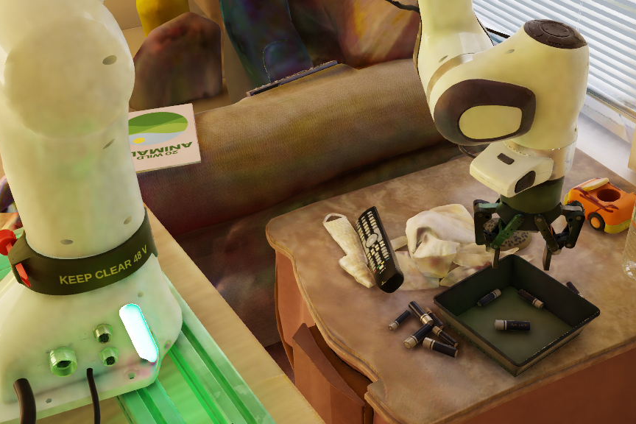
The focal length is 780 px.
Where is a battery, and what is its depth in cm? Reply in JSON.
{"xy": [516, 326], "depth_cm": 113.3}
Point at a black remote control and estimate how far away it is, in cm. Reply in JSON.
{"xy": [389, 266], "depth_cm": 118.8}
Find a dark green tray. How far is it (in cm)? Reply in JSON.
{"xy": [550, 319], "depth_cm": 115.5}
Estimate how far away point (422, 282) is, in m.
1.238
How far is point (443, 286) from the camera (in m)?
1.232
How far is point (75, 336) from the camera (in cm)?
72.2
